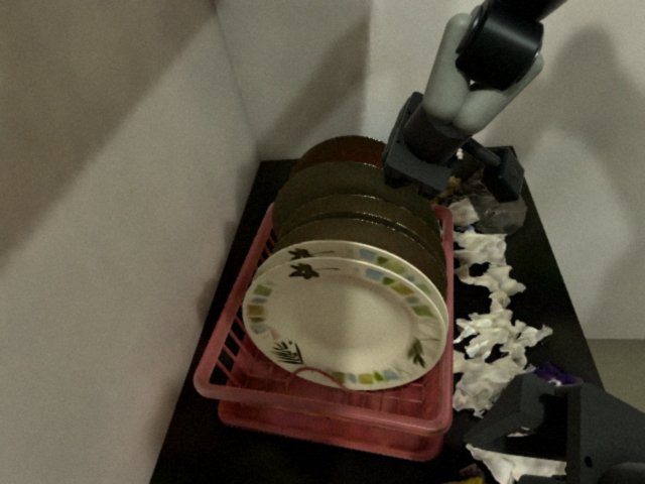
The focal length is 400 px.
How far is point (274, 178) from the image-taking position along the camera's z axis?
37.68 inches

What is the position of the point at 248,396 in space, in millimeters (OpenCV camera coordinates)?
(-87, 182, 473)

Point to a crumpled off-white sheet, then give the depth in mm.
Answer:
(509, 360), 546 mm

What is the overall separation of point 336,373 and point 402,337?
12.0 cm

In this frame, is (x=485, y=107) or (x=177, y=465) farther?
(x=177, y=465)

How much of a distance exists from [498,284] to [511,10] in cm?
44.9

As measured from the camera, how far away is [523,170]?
42.1 centimetres

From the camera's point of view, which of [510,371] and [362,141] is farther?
[362,141]

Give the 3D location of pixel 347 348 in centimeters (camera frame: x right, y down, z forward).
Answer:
(3.3, 14.3, 53.9)

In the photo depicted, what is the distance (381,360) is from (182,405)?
309mm

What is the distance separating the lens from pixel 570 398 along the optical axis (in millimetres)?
164

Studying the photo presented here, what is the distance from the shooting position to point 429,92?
348 millimetres

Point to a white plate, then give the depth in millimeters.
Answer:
[320, 298], 485 millimeters

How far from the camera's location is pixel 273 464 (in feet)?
1.735

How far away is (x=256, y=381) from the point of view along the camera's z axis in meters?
0.609

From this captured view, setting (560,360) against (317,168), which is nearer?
(317,168)

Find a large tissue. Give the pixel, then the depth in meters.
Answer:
(494,246), 0.680 meters

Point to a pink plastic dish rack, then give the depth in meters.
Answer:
(407,427), 0.427 meters

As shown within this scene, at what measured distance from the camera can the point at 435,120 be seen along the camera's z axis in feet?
1.176

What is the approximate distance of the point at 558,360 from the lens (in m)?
0.570

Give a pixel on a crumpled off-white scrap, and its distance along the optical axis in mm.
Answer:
[490, 328], 583 mm

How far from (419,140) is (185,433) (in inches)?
19.90
